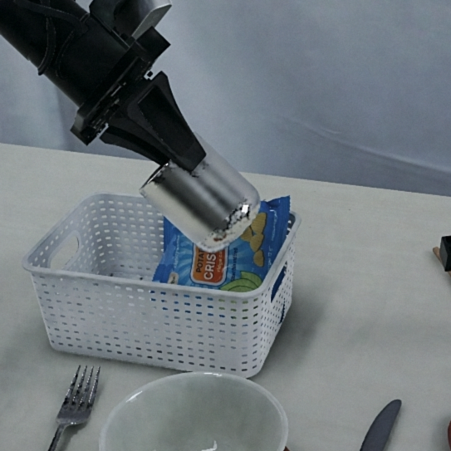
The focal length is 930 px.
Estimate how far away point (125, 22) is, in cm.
75.4
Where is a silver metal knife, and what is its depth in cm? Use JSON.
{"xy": [375, 448], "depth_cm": 69.9}
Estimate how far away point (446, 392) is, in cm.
76.0
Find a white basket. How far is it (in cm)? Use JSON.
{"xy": [183, 344], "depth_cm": 78.1}
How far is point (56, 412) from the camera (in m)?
0.757
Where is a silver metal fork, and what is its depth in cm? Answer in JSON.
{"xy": [79, 416], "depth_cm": 74.7}
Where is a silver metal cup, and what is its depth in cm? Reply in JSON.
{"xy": [221, 205], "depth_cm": 72.2}
